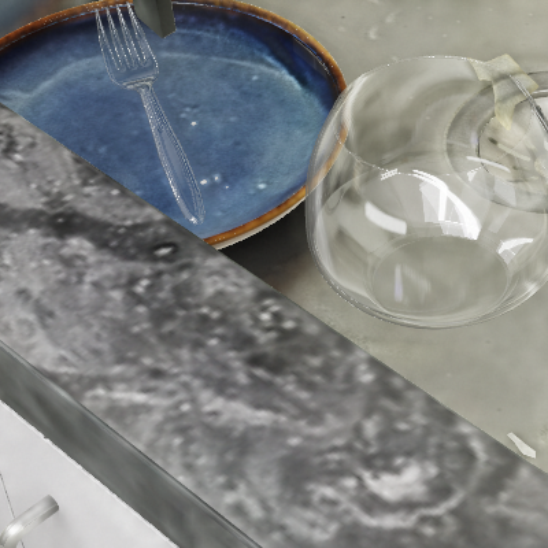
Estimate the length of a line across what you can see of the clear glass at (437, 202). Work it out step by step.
Actual size ≈ 13.0 cm
Edges: (437, 54), (437, 330)
Size in pixels = 330 − 54 = 276 px
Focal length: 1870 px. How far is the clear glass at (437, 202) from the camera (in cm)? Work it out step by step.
Distance = focal length × actual size ÷ size in pixels = 1870 × 13.0 ÷ 276 = 88.1 cm
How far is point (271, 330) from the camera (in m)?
0.665
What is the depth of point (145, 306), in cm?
67.9
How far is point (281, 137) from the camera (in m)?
0.953
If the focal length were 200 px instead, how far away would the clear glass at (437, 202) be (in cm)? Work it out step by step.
Distance = focal length × actual size ÷ size in pixels = 200 × 13.0 ÷ 276 = 9.4 cm
